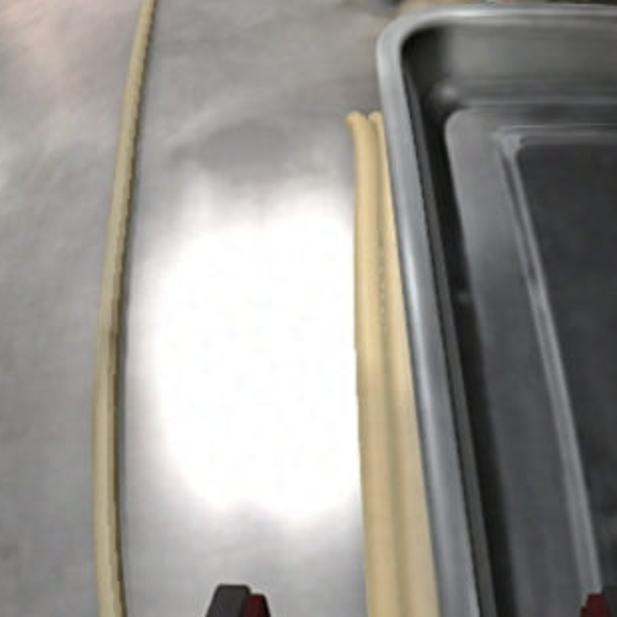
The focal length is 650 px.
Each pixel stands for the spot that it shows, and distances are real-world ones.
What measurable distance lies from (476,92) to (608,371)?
0.528 ft

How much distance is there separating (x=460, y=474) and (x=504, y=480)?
1.79 inches

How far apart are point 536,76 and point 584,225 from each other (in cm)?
9.7

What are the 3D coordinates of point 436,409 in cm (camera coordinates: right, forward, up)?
(3.8, 18.7, -2.9)

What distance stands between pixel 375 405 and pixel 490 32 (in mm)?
189

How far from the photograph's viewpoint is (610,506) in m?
0.199

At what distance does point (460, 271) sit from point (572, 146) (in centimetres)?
8.9

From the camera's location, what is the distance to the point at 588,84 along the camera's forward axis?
11.98 inches

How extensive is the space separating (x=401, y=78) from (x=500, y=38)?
0.224 ft

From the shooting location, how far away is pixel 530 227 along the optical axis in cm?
26.2

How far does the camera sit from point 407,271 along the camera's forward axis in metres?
0.213

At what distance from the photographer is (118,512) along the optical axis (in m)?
0.229

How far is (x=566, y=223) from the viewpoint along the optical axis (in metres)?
0.260

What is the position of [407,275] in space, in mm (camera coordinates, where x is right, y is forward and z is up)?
(32, 212, 11)

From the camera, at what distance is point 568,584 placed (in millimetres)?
191

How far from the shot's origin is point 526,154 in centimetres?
28.3

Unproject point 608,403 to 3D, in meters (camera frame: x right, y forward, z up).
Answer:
(0.109, 0.218, -0.032)

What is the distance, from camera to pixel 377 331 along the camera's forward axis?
24.3 cm
